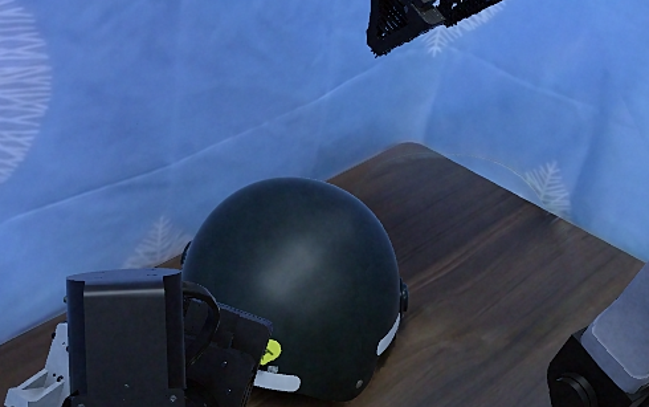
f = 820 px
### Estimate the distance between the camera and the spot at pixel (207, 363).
19.2 inches

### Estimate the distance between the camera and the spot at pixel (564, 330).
34.9 inches

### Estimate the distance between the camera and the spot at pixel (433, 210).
41.1 inches

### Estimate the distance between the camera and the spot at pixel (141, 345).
14.5 inches

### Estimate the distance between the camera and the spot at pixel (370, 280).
29.6 inches

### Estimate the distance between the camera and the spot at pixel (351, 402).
30.5 inches

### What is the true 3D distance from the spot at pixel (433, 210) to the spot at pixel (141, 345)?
28.1 inches

